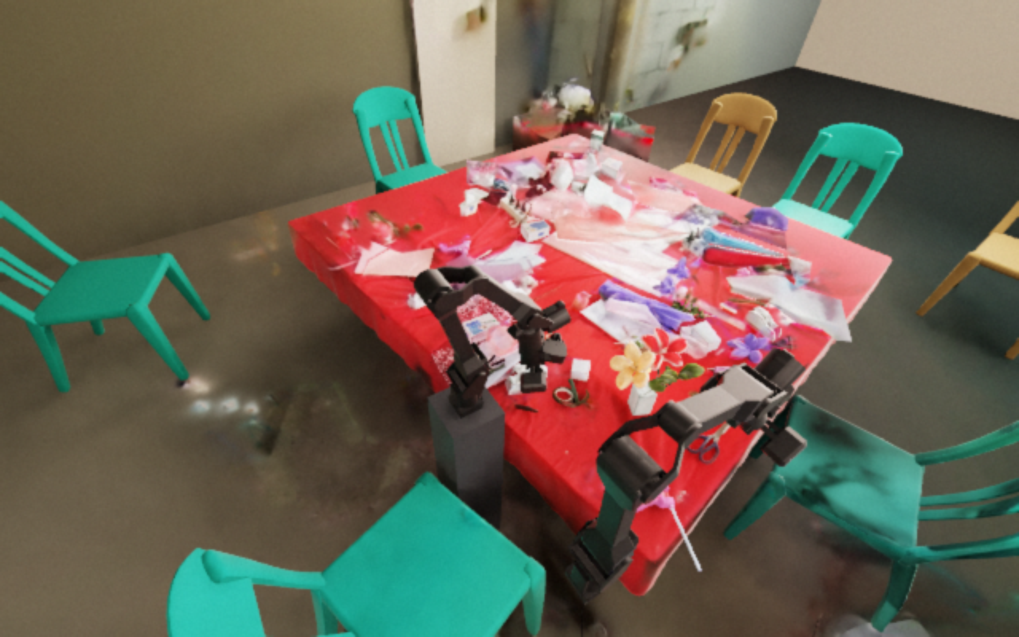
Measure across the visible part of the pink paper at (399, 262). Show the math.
Real size ≈ 23.3 cm
Edge pixels: (369, 262), (431, 262)
Apparent size = 431 - 369 = 62 px
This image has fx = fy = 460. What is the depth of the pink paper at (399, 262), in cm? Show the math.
Depth = focal length · real size / apparent size = 460 · 23.3 / 62 = 172.9 cm
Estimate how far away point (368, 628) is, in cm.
95.3
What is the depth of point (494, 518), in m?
1.455
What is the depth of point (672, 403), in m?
0.594
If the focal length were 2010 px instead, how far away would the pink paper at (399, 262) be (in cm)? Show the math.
Depth = focal length · real size / apparent size = 2010 · 23.3 / 62 = 755.4 cm
